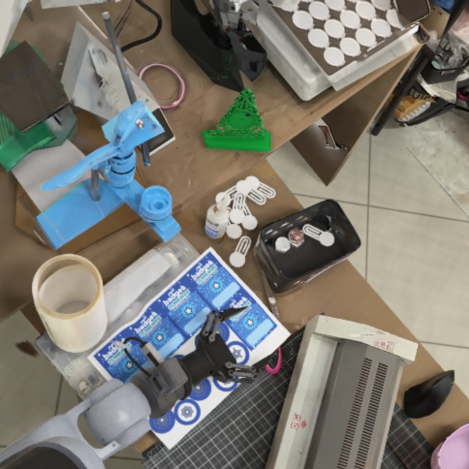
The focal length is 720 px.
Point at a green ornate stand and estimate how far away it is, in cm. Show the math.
Position in the image: (232, 134)
Edges: (204, 143), (262, 118)
Span in the image = √((262 - 204)² + (143 - 118)²) = 63 px
Physical span ≈ 12.9 cm
Distance = focal length × physical span / span in the image = 720 × 12.9 / 63 = 147.4 cm
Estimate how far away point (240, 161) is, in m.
1.45
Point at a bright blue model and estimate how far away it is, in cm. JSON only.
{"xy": [64, 209], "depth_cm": 121.1}
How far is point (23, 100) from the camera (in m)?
1.27
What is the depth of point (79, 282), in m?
1.16
